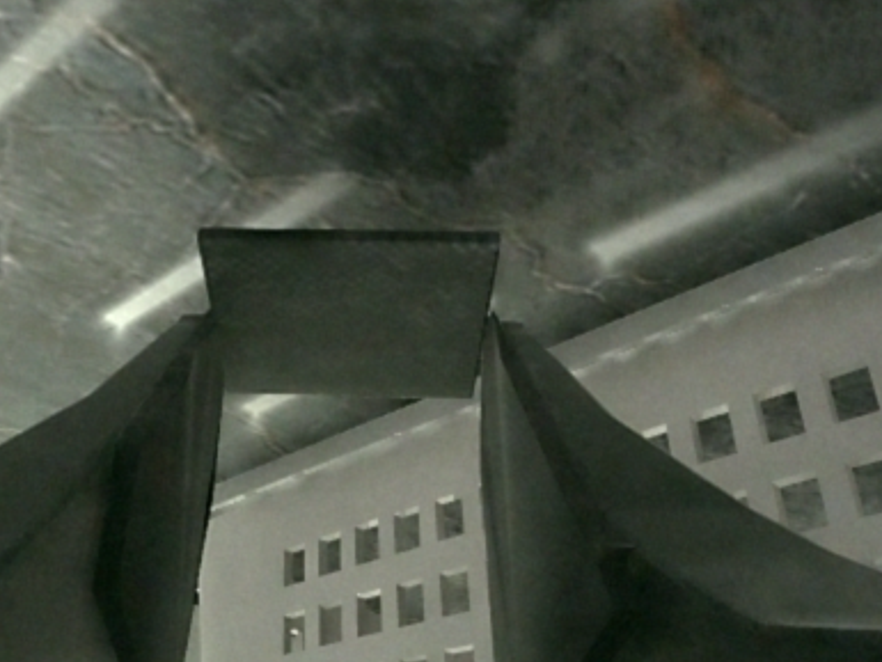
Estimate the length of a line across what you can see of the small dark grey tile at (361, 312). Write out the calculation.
True size: about 3.6 cm
Endpoints: (211, 310), (487, 315)
Apparent size = sqrt((487 - 211)^2 + (315 - 310)^2) = 276 px
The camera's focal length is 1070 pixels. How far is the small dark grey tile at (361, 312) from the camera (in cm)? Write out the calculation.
Distance from the camera = focal length * true size / apparent size = 1070 * 3.6 / 276 = 14.0 cm
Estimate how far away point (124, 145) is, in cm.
14.9
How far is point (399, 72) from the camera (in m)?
0.13
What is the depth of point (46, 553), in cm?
7.9
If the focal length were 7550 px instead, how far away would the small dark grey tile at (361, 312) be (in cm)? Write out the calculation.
Distance from the camera = focal length * true size / apparent size = 7550 * 3.6 / 276 = 98.5 cm
